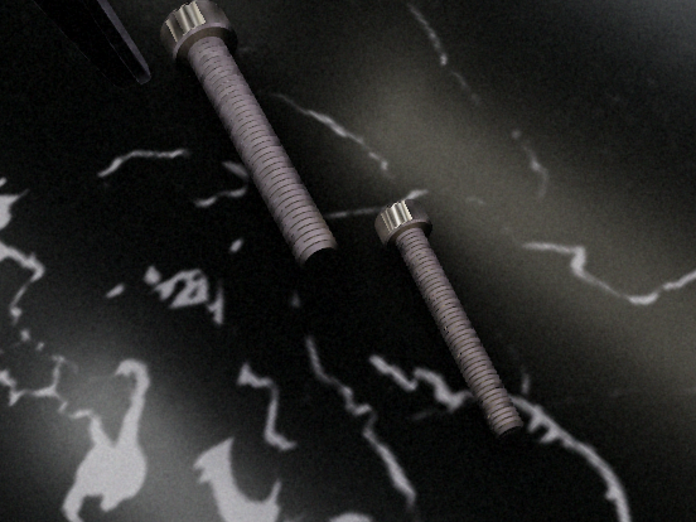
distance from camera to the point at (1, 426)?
15.2 cm
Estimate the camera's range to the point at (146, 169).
17.0 cm
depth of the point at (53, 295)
16.2 cm
